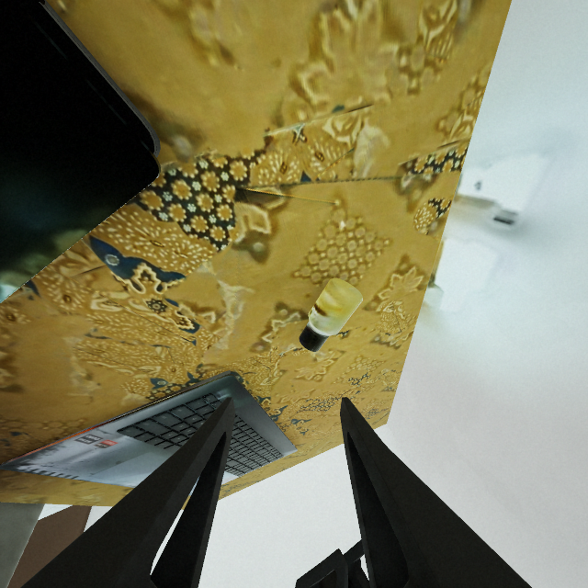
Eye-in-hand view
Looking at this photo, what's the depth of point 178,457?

About 69 mm

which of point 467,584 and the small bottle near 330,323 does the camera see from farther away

The small bottle near 330,323

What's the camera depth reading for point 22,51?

About 63 mm

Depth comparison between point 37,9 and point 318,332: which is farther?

Point 318,332

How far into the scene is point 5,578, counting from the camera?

About 241 mm

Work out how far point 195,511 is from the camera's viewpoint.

About 80 mm

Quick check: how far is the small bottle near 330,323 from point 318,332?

About 16 mm

